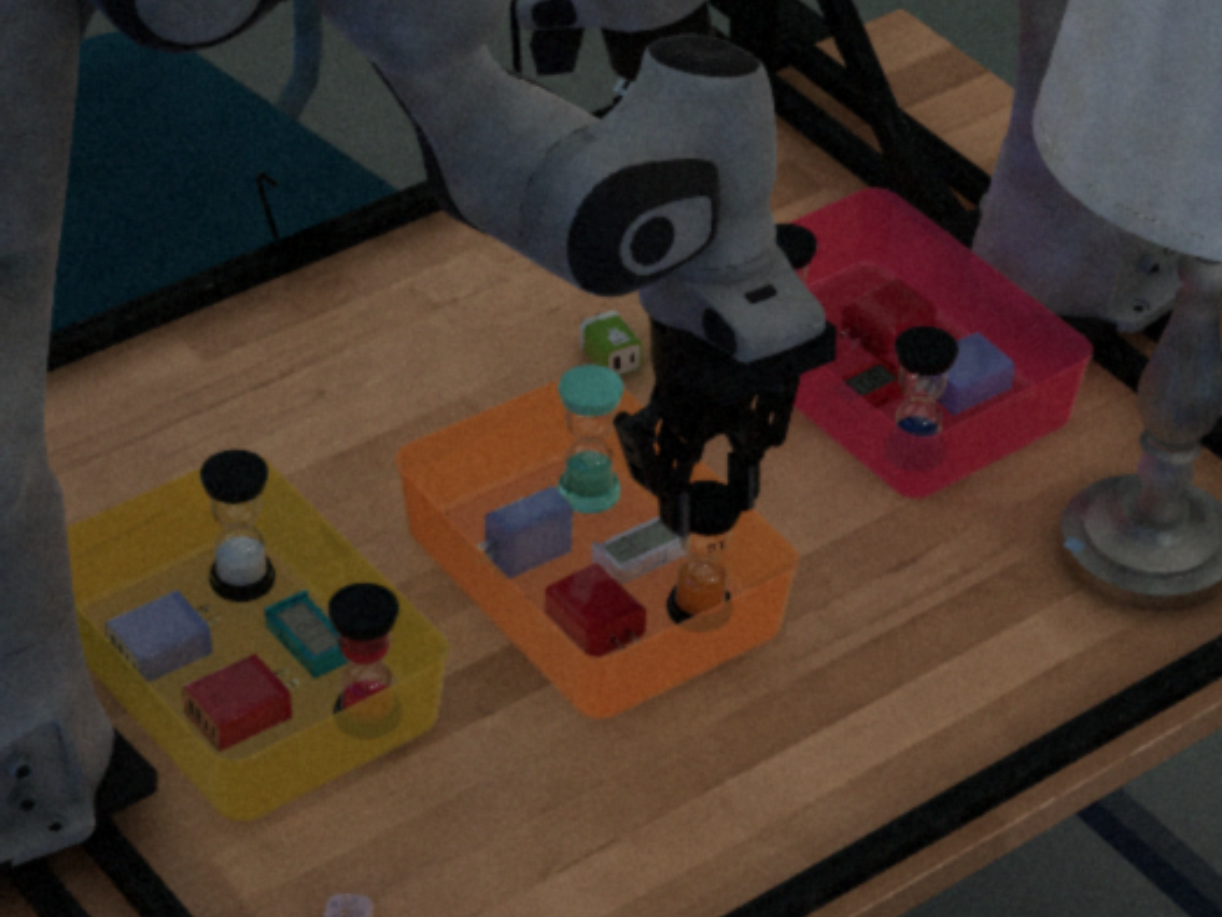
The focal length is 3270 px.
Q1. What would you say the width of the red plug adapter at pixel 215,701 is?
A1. 6 cm

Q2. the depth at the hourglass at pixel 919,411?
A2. 238 cm

